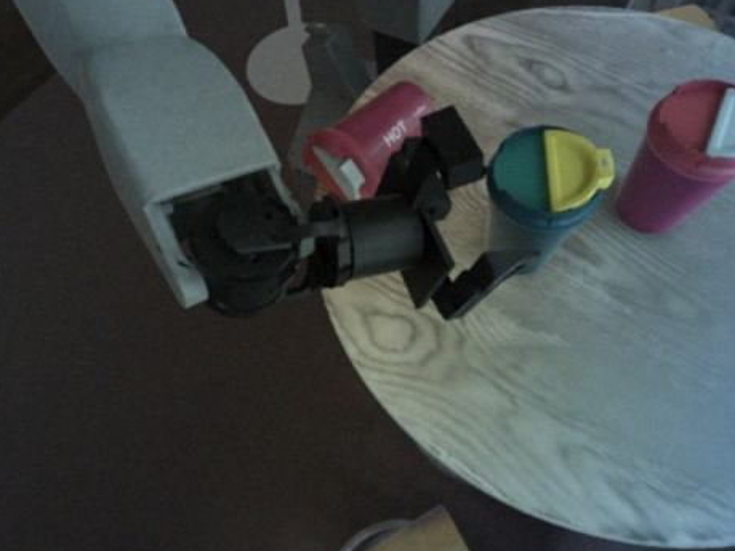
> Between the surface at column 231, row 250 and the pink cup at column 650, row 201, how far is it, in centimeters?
36
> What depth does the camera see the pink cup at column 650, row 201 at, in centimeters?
42
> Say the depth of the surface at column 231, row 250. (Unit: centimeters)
29
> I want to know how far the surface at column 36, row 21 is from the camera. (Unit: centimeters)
33
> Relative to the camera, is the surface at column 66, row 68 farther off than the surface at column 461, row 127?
Yep.
